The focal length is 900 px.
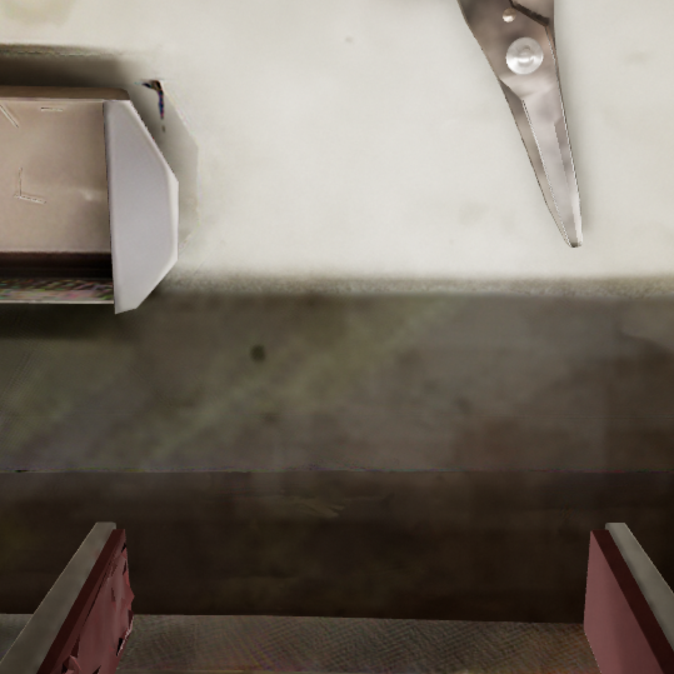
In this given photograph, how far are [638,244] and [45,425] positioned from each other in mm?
223

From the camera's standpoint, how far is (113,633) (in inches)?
6.19

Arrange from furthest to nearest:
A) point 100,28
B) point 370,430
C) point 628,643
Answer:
point 370,430 > point 100,28 > point 628,643

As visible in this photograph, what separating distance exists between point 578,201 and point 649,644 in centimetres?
18.2

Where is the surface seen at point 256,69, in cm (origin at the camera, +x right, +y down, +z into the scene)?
(-2.5, -8.4, 28.0)

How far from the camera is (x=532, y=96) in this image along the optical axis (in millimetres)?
274

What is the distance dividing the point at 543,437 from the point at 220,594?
146mm

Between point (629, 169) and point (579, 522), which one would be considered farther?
point (579, 522)

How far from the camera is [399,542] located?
0.356 meters

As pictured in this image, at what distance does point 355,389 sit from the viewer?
32.7 cm

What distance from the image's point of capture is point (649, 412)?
32.9 cm

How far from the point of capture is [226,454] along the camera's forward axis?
34.1 cm

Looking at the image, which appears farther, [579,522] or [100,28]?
[579,522]

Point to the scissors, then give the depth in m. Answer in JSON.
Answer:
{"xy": [525, 5], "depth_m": 0.265}

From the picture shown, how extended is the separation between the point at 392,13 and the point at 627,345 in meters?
0.141

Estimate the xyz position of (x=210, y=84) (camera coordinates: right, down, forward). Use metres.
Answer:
(-0.040, -0.080, 0.283)

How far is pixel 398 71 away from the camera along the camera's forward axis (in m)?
0.279

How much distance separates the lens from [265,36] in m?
0.276
